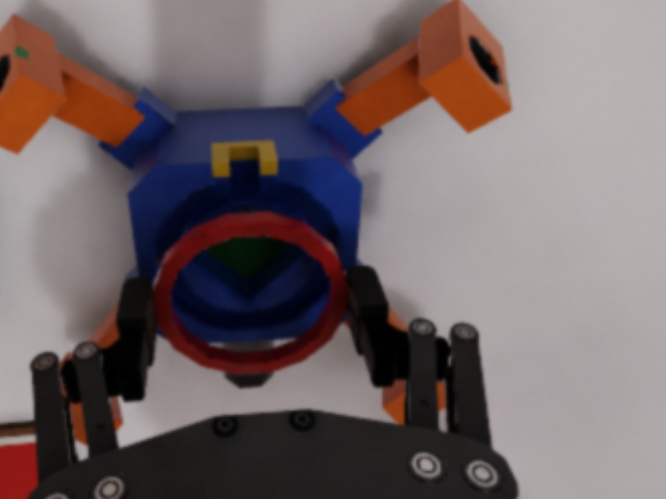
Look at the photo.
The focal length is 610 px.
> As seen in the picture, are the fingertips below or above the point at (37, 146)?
The fingertips appear below the point at (37, 146) in the picture.
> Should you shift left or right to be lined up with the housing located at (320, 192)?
Right, as far as I can tell.
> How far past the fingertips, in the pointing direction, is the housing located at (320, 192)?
0.015 m along the approach axis.
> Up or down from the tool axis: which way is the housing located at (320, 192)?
Move the gripper up.
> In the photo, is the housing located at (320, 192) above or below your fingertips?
In the photo, the housing located at (320, 192) is above the fingertips.
